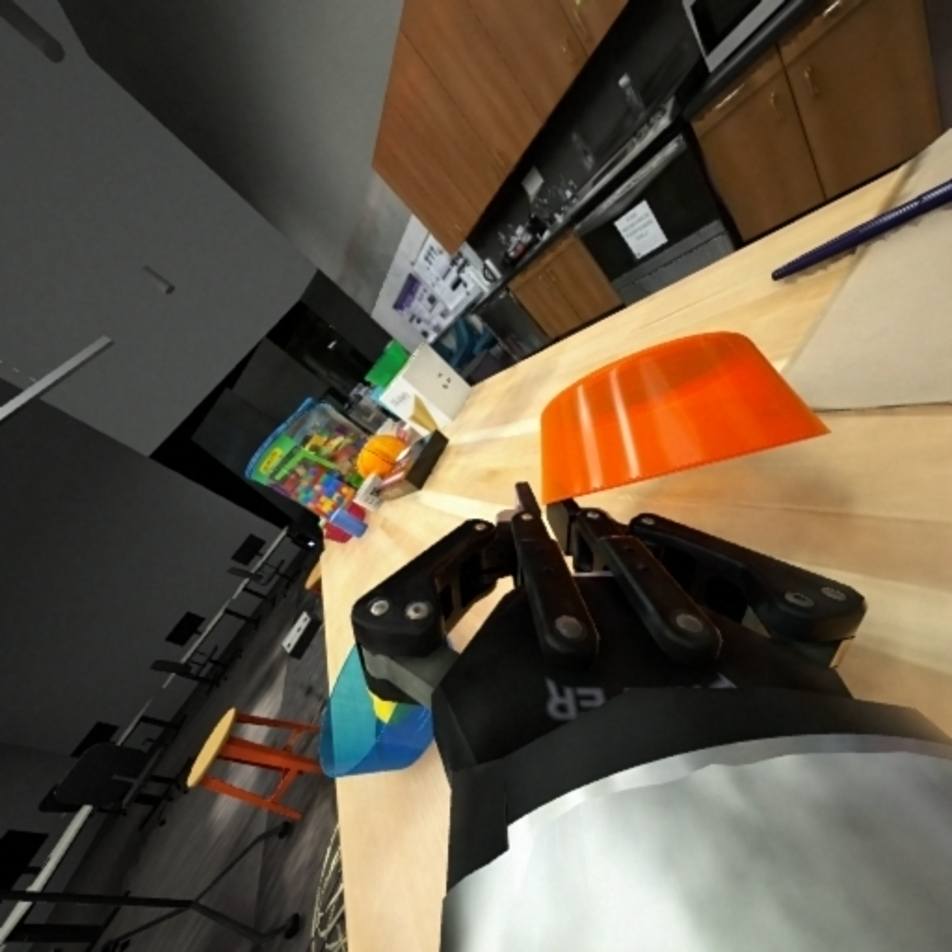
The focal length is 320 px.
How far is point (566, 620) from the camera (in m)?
0.070
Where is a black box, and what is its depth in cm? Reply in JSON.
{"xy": [430, 447], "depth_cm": 63.2}
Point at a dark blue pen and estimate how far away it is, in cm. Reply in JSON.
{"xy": [806, 261], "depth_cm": 22.0}
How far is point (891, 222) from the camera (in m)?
0.190
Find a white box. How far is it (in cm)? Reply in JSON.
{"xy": [426, 406], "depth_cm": 73.3}
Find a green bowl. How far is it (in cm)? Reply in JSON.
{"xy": [391, 367], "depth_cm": 72.2}
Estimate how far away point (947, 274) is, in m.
0.157
